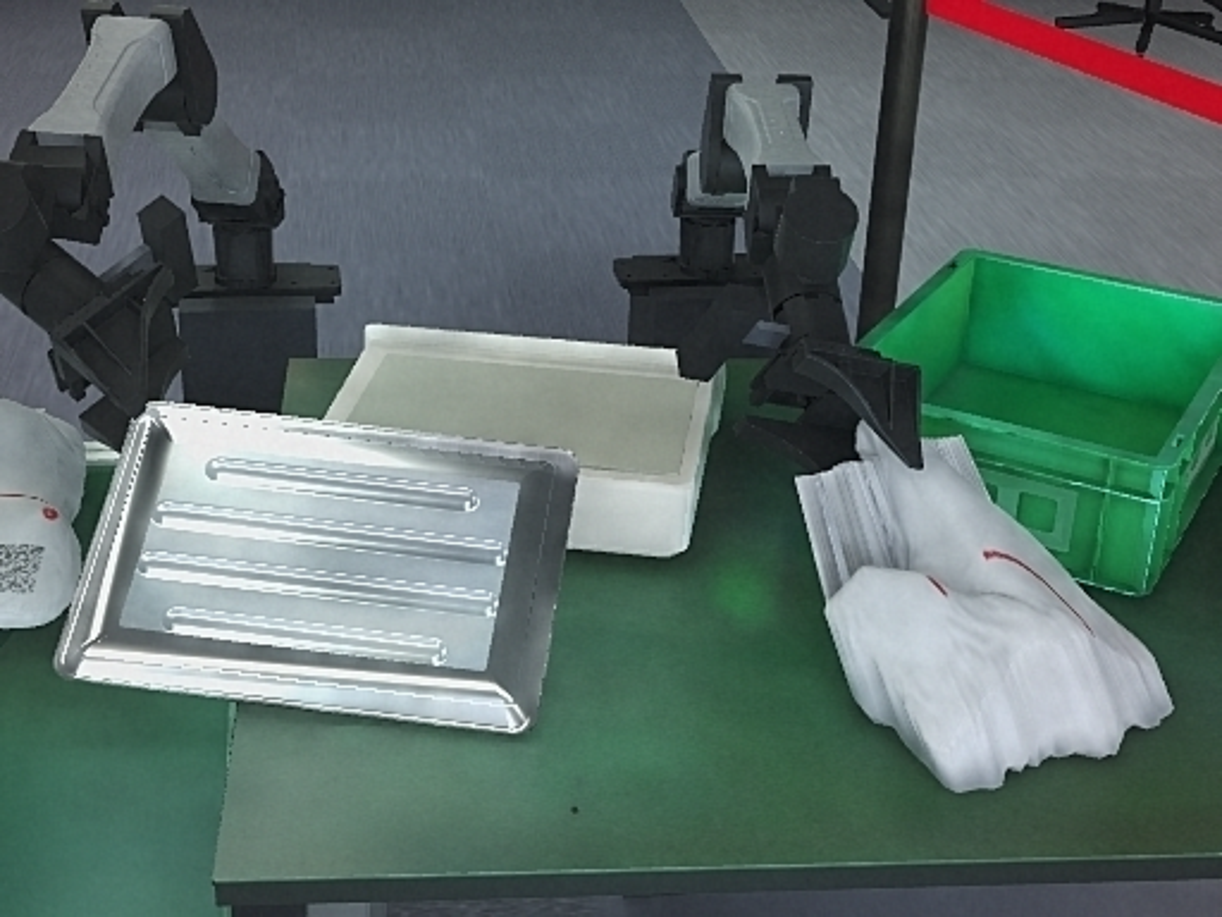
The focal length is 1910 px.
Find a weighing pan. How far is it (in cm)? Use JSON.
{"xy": [313, 562], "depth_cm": 135.0}
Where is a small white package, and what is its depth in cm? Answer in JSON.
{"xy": [989, 612], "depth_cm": 132.1}
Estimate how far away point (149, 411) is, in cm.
143.3
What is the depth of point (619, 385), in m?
1.639
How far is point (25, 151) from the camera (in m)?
1.483
